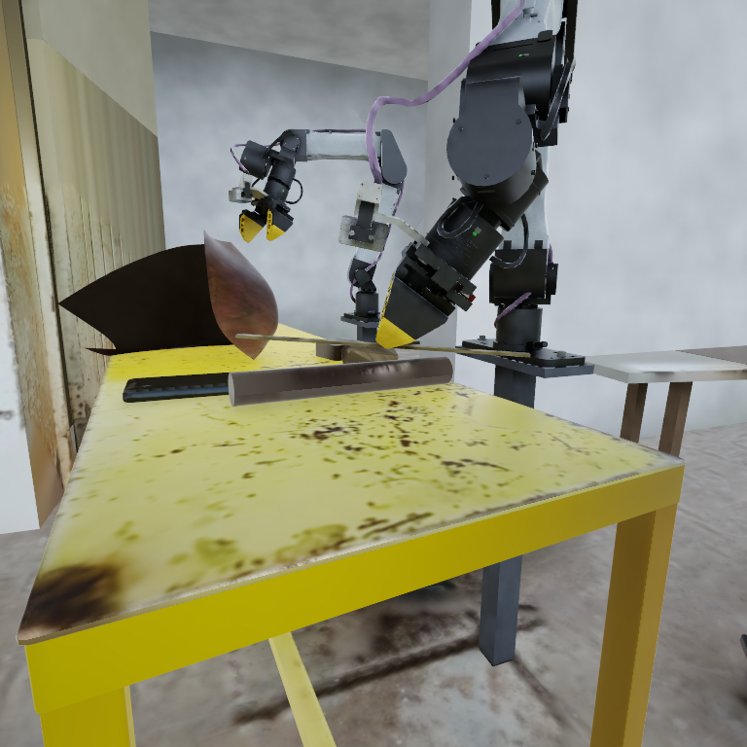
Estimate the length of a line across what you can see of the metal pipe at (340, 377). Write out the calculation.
True size ≈ 2.9 cm
Endpoints: (339, 363), (342, 394)
Apparent size = √((342 - 339)² + (394 - 363)²) = 31 px
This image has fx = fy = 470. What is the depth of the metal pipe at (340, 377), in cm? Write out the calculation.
Distance = focal length × true size / apparent size = 470 × 2.9 / 31 = 44.0 cm
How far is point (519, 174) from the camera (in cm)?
32.1
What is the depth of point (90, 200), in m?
1.44
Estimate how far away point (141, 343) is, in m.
0.70
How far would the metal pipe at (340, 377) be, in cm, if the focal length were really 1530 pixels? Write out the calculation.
Distance = focal length × true size / apparent size = 1530 × 2.9 / 31 = 143.1 cm
